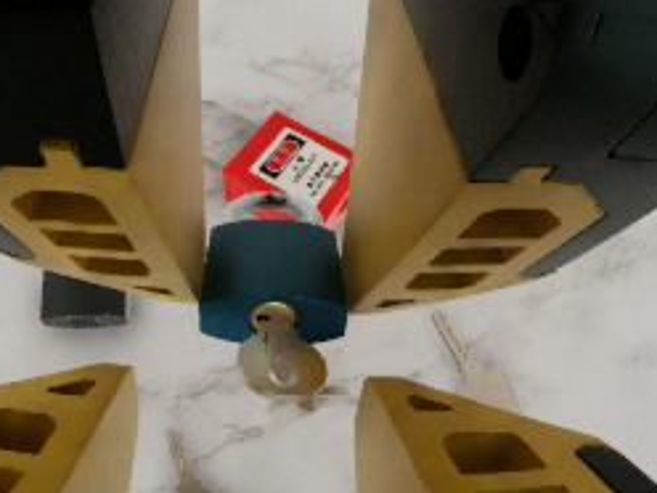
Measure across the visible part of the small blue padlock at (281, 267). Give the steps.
Real size ≈ 2.4 cm
Edges: (204, 267), (341, 267)
Size in pixels = 341 - 204 = 137 px
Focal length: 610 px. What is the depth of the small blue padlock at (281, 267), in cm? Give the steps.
Depth = focal length × real size / size in pixels = 610 × 2.4 / 137 = 10.7 cm
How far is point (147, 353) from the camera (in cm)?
21.0
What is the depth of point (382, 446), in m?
0.07
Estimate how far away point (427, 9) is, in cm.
6.4
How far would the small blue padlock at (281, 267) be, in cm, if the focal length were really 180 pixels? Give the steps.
Depth = focal length × real size / size in pixels = 180 × 2.4 / 137 = 3.2 cm
